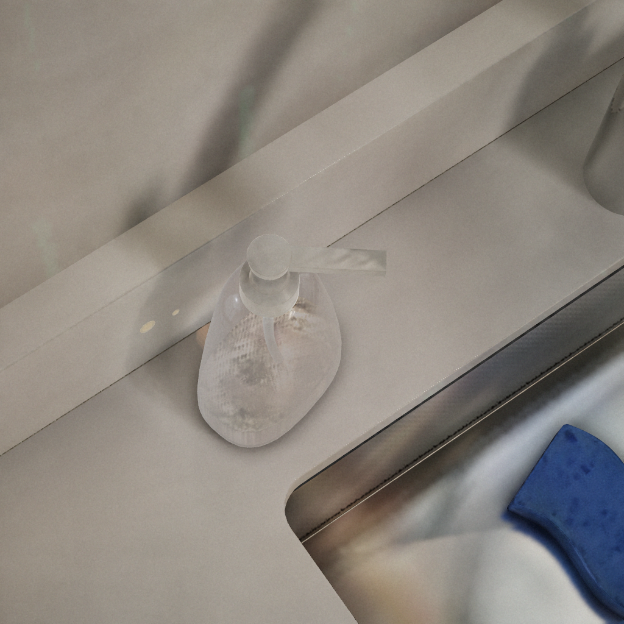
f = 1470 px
Operator: Depth of the spot at pixel x=605, y=231 from the viewer? Answer in centimeters. A rough figure will do. Just the number.
Robot: 82
Operator: Is the camera more than 100 cm away from the spot at pixel x=502, y=87?
Robot: Nope
Operator: Which of the spot at pixel x=490, y=168 and the spot at pixel x=138, y=251 is the camera farther from?
Robot: spot at pixel x=490, y=168
Operator: Along the viewing direction, how far away is the spot at pixel x=30, y=47? Answer in centimeters. A rough figure will do. Just the number.
Robot: 52
Operator: Is the spot at pixel x=54, y=104 less than 30 cm out from the lens?
Robot: Nope
Operator: In this image, is the spot at pixel x=451, y=111 over 130 cm away from the camera?
Robot: Nope
